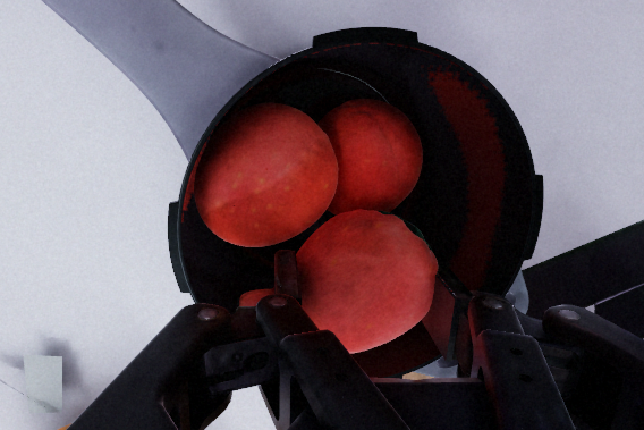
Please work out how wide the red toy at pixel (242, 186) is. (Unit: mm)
I'd put it at 51 millimeters.
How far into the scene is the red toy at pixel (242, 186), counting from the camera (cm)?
About 14.2 centimeters from the camera.
